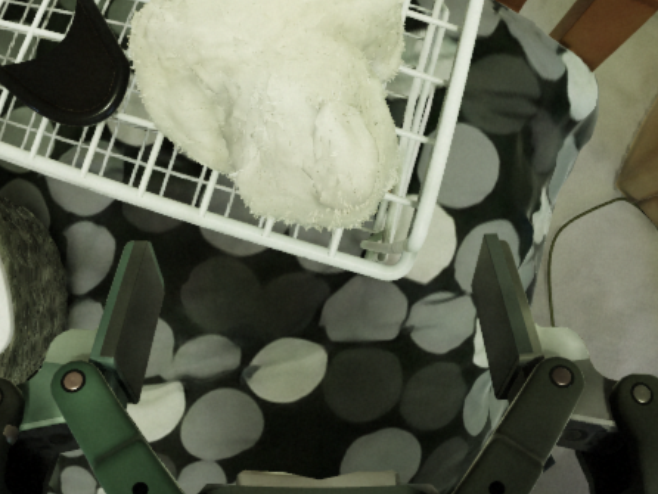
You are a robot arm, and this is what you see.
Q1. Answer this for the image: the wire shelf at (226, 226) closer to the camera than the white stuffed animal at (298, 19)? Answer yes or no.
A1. no

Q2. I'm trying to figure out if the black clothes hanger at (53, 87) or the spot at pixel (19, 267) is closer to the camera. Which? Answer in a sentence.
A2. Of the black clothes hanger at (53, 87) and the spot at pixel (19, 267), the camera is closer to the black clothes hanger at (53, 87).

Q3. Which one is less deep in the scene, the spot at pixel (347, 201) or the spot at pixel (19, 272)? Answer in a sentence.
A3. The nearer to the camera, of the spot at pixel (347, 201) and the spot at pixel (19, 272), is the spot at pixel (347, 201).

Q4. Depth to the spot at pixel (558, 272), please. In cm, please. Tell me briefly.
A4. The depth of the spot at pixel (558, 272) is 135.9 centimetres.

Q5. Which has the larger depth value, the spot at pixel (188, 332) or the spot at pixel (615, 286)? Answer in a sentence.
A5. Between the spot at pixel (188, 332) and the spot at pixel (615, 286), the one lying at greater depth is the spot at pixel (615, 286).

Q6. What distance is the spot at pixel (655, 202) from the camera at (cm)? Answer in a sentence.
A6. The spot at pixel (655, 202) appears at a camera distance of 126.7 centimetres.

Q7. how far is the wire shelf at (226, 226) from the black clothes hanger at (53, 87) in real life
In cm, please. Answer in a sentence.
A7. The straight-line distance between the black clothes hanger at (53, 87) and the wire shelf at (226, 226) is 9.6 centimetres.

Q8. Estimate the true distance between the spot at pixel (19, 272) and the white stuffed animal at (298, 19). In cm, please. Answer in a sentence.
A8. The direct distance between the spot at pixel (19, 272) and the white stuffed animal at (298, 19) works out to 36.4 centimetres.

